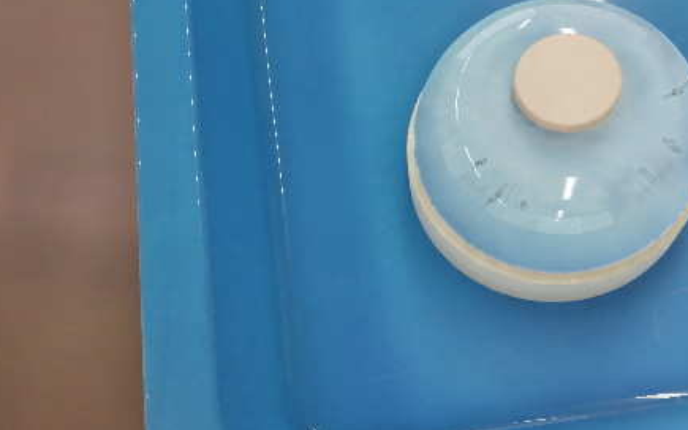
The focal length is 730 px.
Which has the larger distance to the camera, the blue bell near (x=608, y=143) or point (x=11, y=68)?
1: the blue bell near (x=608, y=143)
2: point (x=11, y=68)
2
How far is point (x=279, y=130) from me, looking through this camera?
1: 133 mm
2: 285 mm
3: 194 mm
3
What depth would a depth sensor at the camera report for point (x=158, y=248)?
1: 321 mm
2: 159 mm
2
